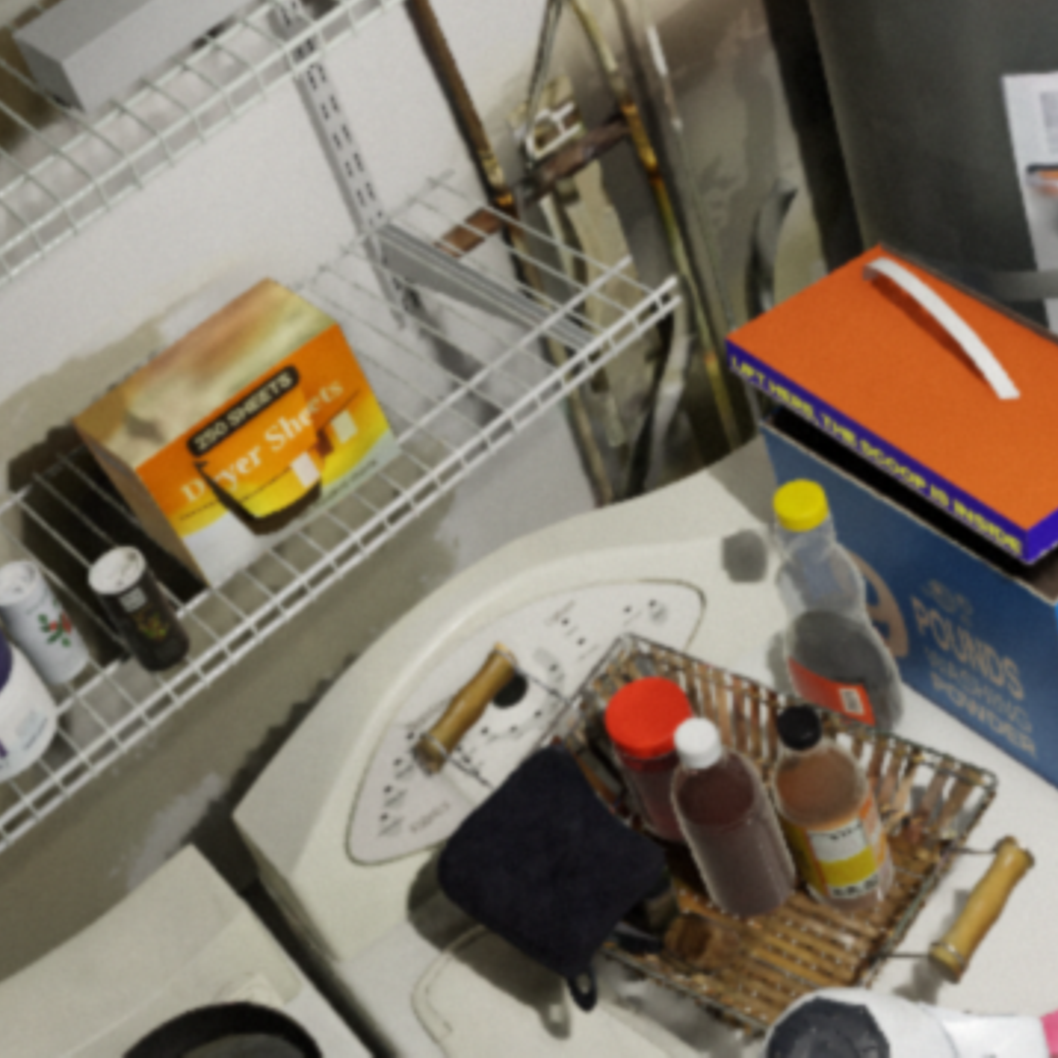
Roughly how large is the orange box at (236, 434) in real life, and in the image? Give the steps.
Physical span ≈ 19.9 cm
Edge pixels: (133, 507), (354, 353)
Span in pixels = √((354 − 133)² + (507 − 353)²) = 269 px
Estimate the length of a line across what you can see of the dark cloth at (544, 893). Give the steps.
Physical span ≈ 12.6 cm
Edge pixels: (505, 941), (613, 812)
Span in pixels = √((613 − 505)² + (941 − 812)²) = 168 px
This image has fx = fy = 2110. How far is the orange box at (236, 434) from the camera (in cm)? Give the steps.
Depth = focal length × physical span / span in pixels = 2110 × 19.9 / 269 = 156.1 cm
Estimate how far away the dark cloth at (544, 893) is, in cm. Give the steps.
Depth = focal length × physical span / span in pixels = 2110 × 12.6 / 168 = 158.2 cm
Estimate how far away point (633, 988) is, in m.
1.553
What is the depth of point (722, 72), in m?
2.044
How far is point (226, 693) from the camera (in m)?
1.991
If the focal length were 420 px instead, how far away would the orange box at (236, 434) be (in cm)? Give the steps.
Depth = focal length × physical span / span in pixels = 420 × 19.9 / 269 = 31.1 cm
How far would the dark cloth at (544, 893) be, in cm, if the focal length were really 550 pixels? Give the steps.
Depth = focal length × physical span / span in pixels = 550 × 12.6 / 168 = 41.2 cm
